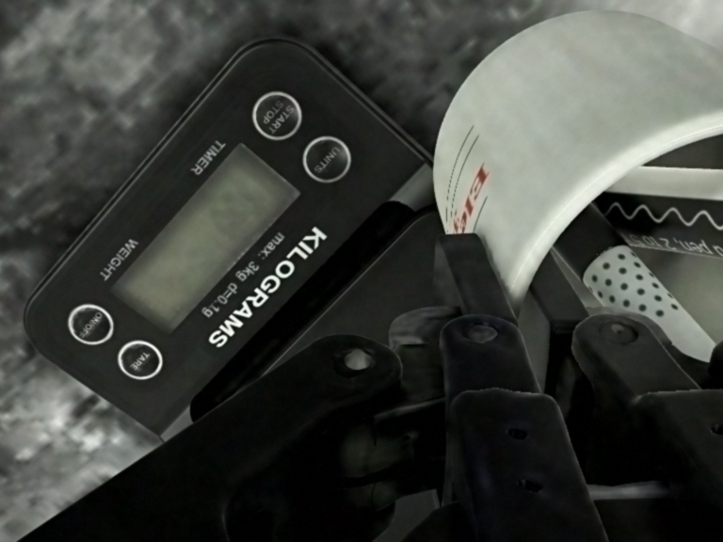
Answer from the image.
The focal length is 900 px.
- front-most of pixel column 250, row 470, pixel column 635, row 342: pixel column 250, row 470
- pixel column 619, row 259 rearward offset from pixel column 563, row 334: 5.0 centimeters
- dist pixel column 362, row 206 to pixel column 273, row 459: 17.4 centimeters
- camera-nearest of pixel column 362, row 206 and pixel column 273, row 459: pixel column 273, row 459
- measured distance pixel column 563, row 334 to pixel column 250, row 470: 5.8 centimeters
